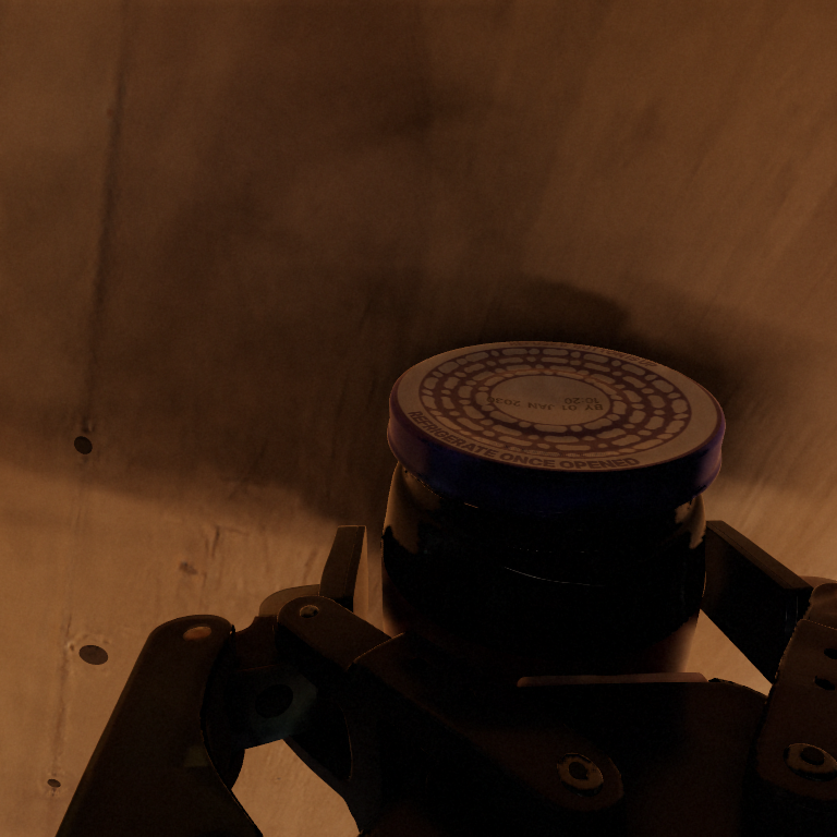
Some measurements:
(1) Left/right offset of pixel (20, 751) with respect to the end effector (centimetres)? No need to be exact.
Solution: Something like 17 cm to the left.
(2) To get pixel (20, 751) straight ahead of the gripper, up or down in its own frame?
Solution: Move down.
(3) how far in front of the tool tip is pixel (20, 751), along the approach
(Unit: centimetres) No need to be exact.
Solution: Roughly 3 cm ahead of the tips.
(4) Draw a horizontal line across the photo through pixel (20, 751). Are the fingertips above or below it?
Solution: The fingertips appear above pixel (20, 751) in the photo.
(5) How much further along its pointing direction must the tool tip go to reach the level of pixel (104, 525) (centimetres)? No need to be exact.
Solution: 1 cm.
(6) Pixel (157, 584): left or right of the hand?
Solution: Left for pixel (157, 584).
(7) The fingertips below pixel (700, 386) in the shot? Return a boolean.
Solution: True.
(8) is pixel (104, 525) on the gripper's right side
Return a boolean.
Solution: False
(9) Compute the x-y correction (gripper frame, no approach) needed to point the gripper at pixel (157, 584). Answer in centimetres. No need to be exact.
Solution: You'd move 11 cm to the left and 2 cm down.
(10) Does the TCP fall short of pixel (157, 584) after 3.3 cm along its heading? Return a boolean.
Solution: False
